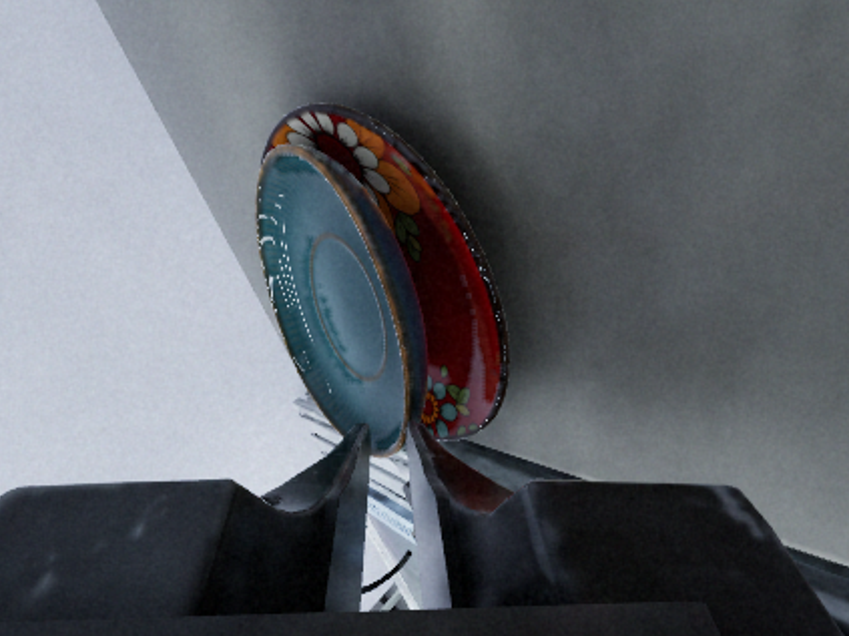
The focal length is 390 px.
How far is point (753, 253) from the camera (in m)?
0.092
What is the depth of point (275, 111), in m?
0.187
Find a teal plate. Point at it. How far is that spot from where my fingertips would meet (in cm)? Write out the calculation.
Where the fingertips would meet: pixel (387, 417), depth ≈ 14.4 cm
Teal plate: pixel (356, 344), depth ≈ 19.2 cm
Ahead = object depth − fingertip depth = 19.2 − 14.4 = 4.8 cm
Right of the fingertips ≈ -1.7 cm
Down from the fingertips ≈ -3.0 cm
Distance = √(ahead² + right² + down²) = √(4.8² + (-1.7)² + (-3.0)²) = 5.9 cm
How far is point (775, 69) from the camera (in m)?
0.075
